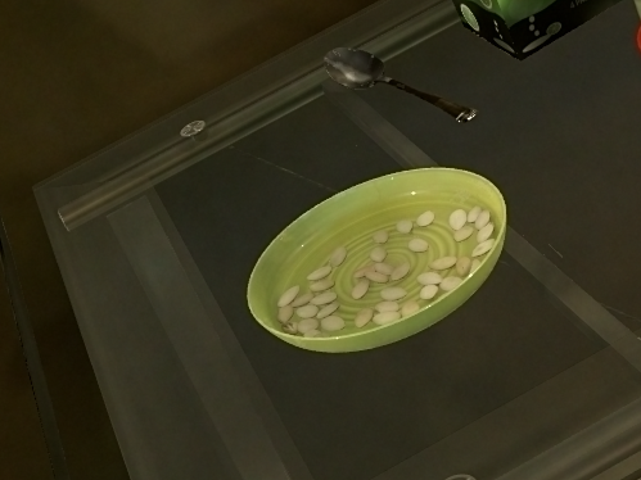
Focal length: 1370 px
Estimate how far from the lens the green plate located at x=342, y=211 is. A rough figure will do. Reply in plain English.
The green plate located at x=342, y=211 sits about 100 cm away.
In this picture, how far from the camera is the silver spoon located at x=341, y=67? A rough figure will do. Reply in plain English.
The camera is 120 cm from the silver spoon located at x=341, y=67.
what is distance between the green plate located at x=342, y=211 and the silver spoon located at x=341, y=67
A rough figure will do. Reply in plain English.
Around 24 cm.
What's the camera depth reading for pixel x=310, y=329? A rough figure will do. Reply in plain English.
Around 90 cm.
Give the depth of pixel x=373, y=311 relative to the camera. A rough figure will do. Reply in plain English.
Depth: 89 cm.
